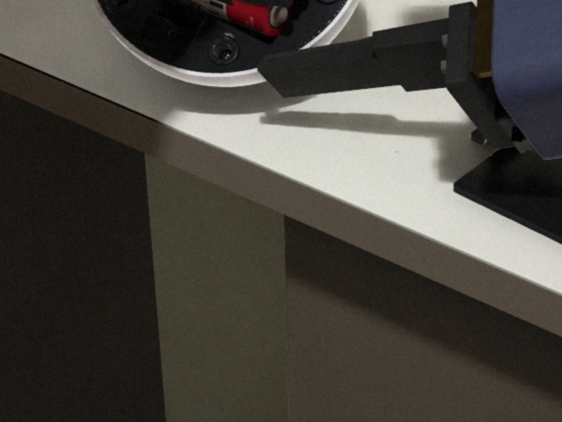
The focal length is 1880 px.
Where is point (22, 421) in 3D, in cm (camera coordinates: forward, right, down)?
(119.1, -16.3, 13.3)

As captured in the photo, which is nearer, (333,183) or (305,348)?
(333,183)

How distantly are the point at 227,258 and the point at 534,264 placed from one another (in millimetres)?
791

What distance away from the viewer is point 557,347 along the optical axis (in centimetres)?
53.4

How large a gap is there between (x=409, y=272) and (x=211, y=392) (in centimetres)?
84.3

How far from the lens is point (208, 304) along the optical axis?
1.333 metres

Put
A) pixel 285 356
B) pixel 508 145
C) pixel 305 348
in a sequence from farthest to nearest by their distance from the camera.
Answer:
pixel 285 356, pixel 305 348, pixel 508 145

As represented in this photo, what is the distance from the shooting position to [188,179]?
1.275 meters

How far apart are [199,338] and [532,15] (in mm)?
897

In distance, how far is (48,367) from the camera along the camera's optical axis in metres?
1.192

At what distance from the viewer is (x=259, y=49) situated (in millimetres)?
548

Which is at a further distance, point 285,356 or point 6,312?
point 285,356

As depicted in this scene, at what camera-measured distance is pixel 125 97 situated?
577 mm

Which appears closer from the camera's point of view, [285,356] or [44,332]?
[44,332]

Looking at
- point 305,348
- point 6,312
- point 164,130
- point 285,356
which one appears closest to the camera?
point 164,130

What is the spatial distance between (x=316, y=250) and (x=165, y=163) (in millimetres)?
711

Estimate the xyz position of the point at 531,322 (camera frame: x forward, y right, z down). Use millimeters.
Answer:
(512, 68, 30)

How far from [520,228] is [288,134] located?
80 mm

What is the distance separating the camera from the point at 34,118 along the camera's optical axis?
109.0 cm

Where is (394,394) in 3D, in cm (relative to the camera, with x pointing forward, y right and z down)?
(59.0, 3.6, 5.8)

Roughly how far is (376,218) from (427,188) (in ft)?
0.063

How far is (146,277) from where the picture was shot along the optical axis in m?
1.248

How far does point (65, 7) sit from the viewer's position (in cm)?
62.1
